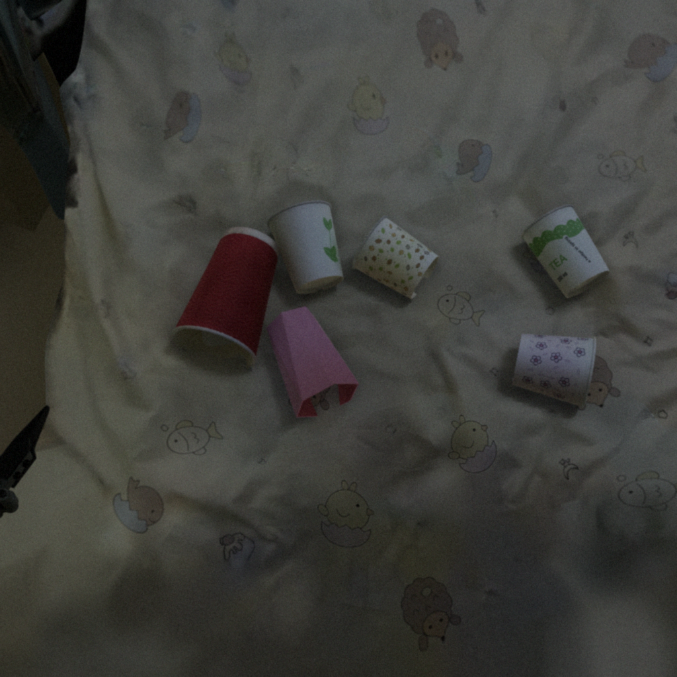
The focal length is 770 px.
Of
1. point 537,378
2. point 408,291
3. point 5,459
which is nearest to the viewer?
point 5,459

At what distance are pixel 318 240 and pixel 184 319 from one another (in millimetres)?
161

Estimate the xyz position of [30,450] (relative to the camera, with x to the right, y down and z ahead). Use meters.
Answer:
(-0.217, 0.079, 0.546)

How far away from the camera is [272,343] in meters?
0.787

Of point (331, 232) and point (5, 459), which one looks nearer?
point (5, 459)

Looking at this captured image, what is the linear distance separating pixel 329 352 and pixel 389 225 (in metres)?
0.152

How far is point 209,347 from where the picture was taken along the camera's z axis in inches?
32.40

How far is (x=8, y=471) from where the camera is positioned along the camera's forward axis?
52.0cm

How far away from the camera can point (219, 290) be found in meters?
0.764

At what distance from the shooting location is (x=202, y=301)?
76.2cm

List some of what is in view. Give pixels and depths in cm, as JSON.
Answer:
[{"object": "leaf-patterned paper cup", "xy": [389, 251], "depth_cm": 80.0}, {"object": "pale pink patterned paper cup", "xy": [571, 373], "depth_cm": 74.8}, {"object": "white paper cup", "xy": [311, 272], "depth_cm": 79.7}, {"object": "red rippled paper cup", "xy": [237, 300], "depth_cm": 76.4}, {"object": "pink faceted plastic cup", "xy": [307, 365], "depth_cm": 75.2}]

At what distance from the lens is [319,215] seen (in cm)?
80.7

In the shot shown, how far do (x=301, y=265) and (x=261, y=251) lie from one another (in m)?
0.043

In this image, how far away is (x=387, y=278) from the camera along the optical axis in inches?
31.92

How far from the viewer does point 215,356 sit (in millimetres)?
822

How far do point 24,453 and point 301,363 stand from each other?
29.3 centimetres

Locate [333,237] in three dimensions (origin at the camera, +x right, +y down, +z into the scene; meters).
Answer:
(-0.005, -0.107, 0.818)

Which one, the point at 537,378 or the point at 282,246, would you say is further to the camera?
the point at 282,246
